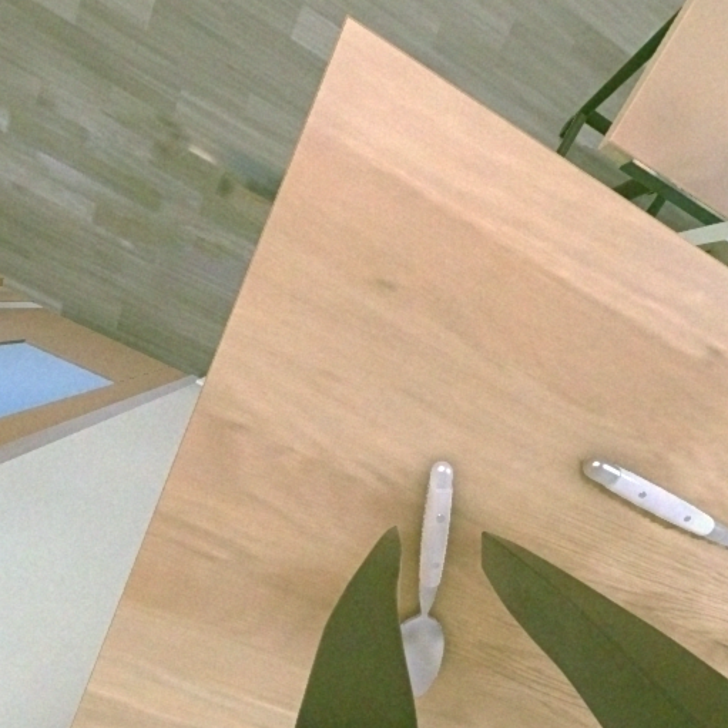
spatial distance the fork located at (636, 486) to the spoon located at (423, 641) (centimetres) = 17
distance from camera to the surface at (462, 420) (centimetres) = 15
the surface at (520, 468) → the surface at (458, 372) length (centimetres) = 7
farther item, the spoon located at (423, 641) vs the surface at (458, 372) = spoon located at (423, 641)
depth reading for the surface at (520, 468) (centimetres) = 16
